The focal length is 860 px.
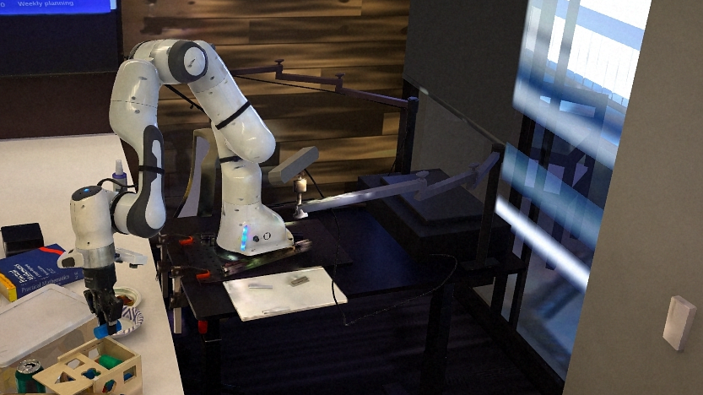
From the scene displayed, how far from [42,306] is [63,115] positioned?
62.74 inches

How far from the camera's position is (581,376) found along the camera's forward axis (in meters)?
2.345

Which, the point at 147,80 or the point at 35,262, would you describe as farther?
the point at 35,262

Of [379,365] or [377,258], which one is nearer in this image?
[377,258]

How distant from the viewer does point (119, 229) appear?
201.4 centimetres

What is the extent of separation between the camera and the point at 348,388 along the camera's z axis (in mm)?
3442

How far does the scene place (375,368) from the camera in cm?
358.1

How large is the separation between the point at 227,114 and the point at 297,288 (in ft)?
1.684

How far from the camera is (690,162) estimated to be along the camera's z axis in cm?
189.2

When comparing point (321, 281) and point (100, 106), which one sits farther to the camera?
point (100, 106)

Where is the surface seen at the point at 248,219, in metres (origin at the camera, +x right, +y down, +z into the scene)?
(-0.291, 0.063, 2.415)

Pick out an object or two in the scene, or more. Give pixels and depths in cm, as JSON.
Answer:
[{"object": "wooden box", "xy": [136, 393], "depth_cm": 208.3}, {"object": "white board", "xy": [299, 284], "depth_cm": 238.3}, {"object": "container", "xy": [55, 312], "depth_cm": 222.7}]

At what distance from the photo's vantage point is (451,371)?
11.804ft

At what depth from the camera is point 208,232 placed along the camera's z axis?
2573 mm

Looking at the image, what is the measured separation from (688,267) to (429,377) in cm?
124.8

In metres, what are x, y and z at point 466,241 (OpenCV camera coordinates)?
(0.347, 0.134, 2.594)

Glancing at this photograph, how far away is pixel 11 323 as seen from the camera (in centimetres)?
216.7

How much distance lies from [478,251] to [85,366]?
45.44 inches
